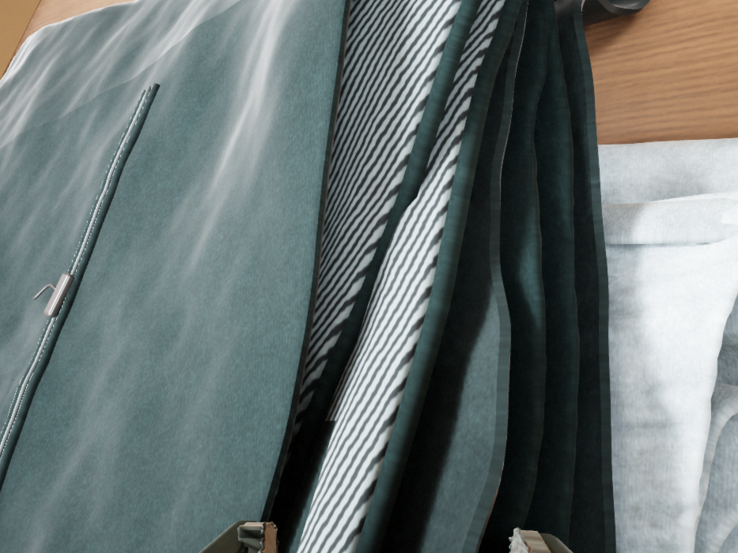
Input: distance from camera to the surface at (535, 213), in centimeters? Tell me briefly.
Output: Somewhere near 13.2 centimeters.
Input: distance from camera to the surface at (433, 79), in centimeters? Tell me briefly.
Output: Somewhere near 13.2 centimeters.
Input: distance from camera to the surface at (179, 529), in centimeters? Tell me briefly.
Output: Somewhere near 12.4 centimeters.
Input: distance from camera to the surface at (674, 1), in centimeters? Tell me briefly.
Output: Somewhere near 20.1 centimeters.
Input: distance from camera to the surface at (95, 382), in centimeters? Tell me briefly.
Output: Somewhere near 16.9 centimeters.
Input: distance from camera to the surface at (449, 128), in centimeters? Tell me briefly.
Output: Somewhere near 13.4 centimeters.
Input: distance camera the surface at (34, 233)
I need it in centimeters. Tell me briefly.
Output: It's about 21.7 centimeters away.
